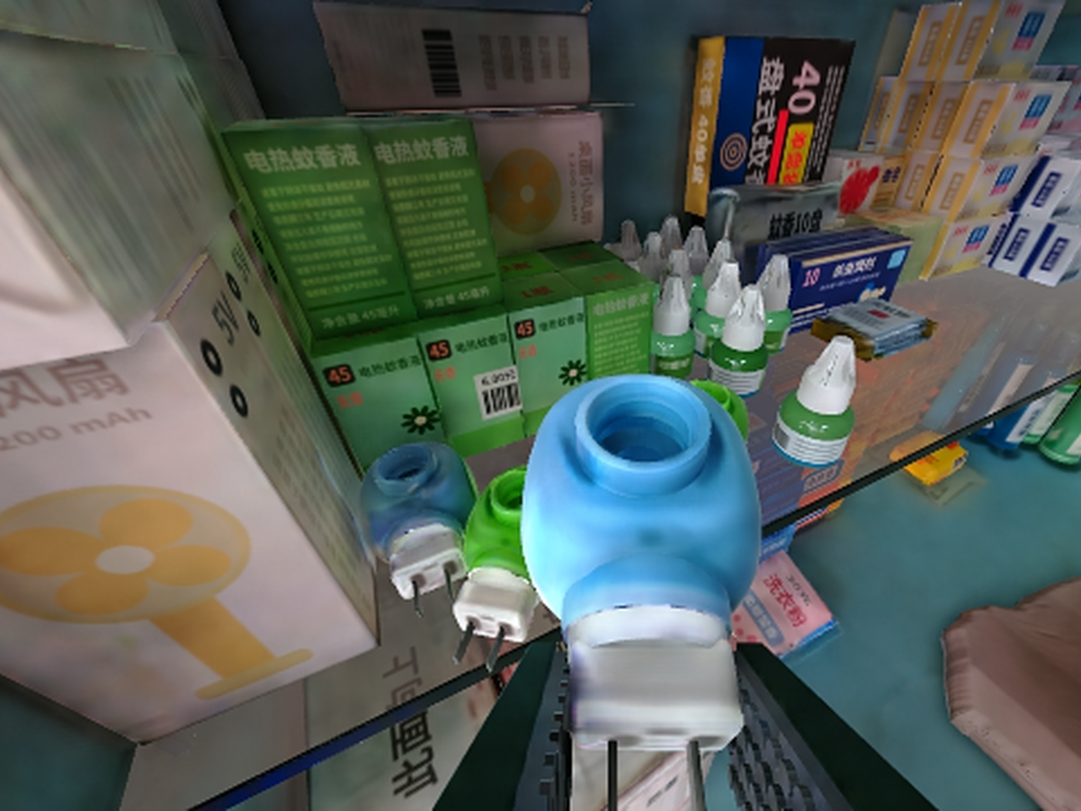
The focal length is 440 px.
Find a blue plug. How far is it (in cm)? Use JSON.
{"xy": [654, 665], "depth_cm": 7.0}
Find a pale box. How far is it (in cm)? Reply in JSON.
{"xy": [365, 50], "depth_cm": 23.4}
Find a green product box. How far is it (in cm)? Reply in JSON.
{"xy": [336, 221], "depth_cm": 18.6}
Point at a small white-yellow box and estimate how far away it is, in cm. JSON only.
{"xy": [928, 19], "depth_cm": 42.5}
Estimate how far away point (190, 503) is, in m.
0.114
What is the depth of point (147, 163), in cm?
10.7
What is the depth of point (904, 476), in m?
0.626
